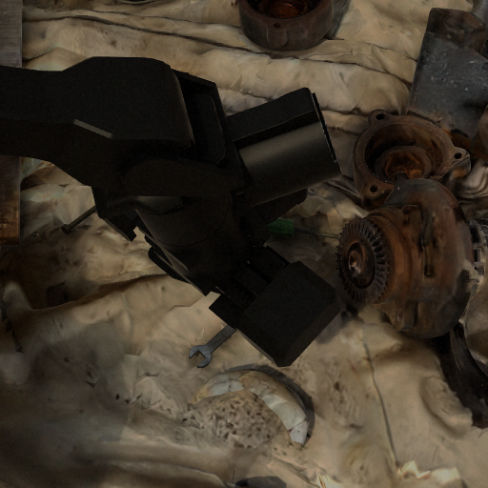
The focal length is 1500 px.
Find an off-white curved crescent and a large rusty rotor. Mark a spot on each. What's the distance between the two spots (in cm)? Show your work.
Off-white curved crescent: pixel (251, 380), depth: about 107.2 cm
Large rusty rotor: pixel (425, 225), depth: about 109.8 cm
Difference in the image plane: about 16.9 cm
Depth difference = 109.8 - 107.2 = 2.6 cm
Total distance = sqrt(difference in the image plane^2 + depth difference^2) = sqrt(16.9^2 + 2.6^2) = 17.1 cm
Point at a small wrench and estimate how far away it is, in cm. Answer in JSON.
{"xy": [219, 335], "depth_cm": 111.0}
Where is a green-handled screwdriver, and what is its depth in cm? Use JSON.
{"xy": [275, 229], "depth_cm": 117.1}
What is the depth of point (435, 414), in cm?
108.6
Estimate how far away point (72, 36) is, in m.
1.25
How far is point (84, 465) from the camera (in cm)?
106.0
